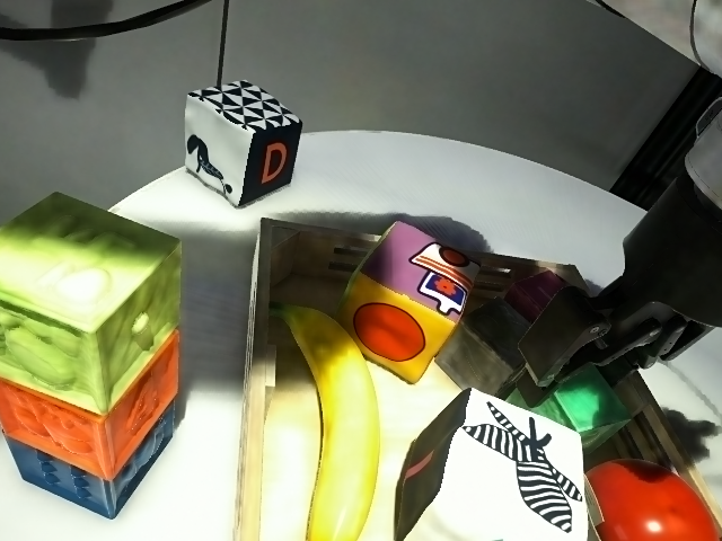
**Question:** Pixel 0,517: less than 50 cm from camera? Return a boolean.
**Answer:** true

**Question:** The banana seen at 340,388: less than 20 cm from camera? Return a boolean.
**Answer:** false

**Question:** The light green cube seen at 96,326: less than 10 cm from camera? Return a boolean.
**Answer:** false

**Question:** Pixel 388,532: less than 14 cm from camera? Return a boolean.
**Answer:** false

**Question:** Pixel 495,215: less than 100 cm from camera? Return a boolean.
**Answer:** true

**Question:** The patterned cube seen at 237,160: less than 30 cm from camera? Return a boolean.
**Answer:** false

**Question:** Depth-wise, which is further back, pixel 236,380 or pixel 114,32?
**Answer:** The more distant is pixel 236,380.

